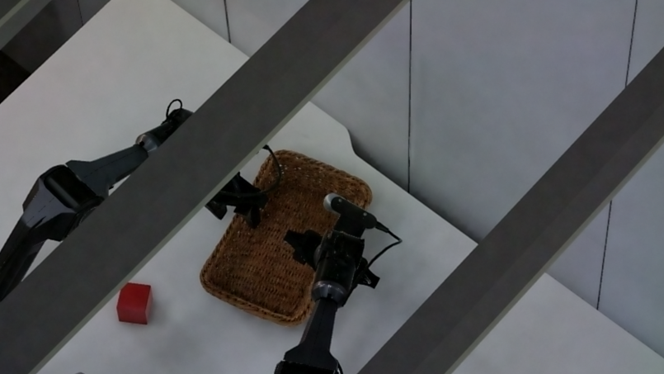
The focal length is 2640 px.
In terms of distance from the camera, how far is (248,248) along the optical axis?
4.372m

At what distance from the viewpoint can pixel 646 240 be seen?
4023mm

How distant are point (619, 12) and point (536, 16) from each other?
20.4 centimetres

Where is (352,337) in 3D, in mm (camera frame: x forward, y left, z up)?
(4305, -34, -244)

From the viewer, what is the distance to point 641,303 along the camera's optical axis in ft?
13.754

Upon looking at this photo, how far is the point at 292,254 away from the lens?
14.302ft

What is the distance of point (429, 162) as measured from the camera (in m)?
4.374

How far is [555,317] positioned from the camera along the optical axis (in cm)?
431.3

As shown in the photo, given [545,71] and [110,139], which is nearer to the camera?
[545,71]

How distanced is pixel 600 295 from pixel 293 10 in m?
0.680

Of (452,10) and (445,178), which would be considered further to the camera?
(445,178)

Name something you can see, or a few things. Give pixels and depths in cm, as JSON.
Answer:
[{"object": "red cube", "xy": [130, 298], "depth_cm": 429.5}]

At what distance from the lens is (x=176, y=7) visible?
4630 mm

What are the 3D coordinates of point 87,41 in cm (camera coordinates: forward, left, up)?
(460.0, 42.6, 25.3)

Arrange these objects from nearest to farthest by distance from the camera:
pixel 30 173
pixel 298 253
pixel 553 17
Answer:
pixel 553 17
pixel 298 253
pixel 30 173

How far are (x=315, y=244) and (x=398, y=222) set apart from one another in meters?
0.245

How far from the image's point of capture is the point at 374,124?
4414 mm

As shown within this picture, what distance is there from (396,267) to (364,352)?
16.4 centimetres
